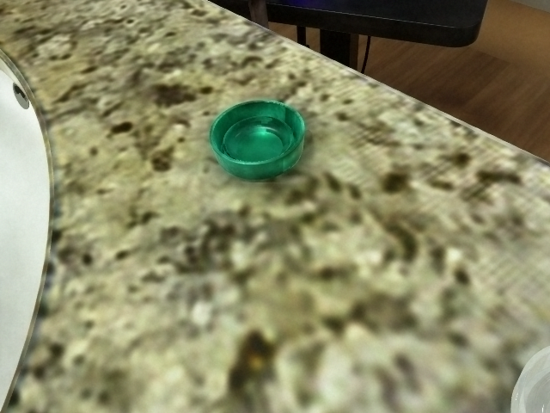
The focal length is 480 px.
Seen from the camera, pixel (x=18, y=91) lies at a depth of 27 cm.
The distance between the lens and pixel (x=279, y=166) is 15 cm.
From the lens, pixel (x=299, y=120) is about 16 cm away.
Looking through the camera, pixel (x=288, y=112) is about 17 cm away.
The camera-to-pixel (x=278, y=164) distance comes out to 15 cm.
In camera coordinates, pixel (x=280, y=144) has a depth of 17 cm.
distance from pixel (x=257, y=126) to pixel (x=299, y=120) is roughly 2 cm
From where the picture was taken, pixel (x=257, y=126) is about 17 cm away.
